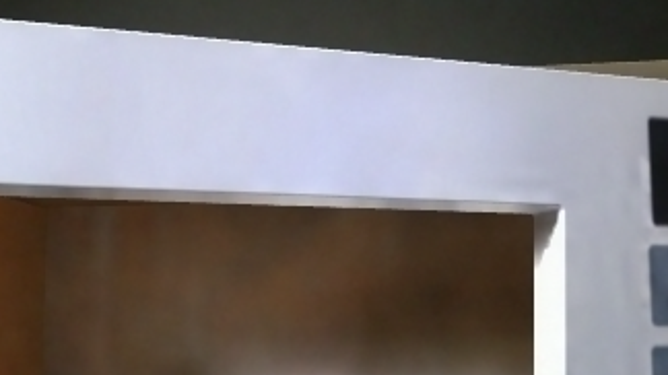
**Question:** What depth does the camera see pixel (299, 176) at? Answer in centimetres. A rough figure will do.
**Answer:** 9 centimeters

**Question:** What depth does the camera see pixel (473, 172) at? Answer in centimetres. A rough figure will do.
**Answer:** 10 centimeters

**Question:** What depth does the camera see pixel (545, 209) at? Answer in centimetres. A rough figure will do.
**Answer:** 10 centimeters

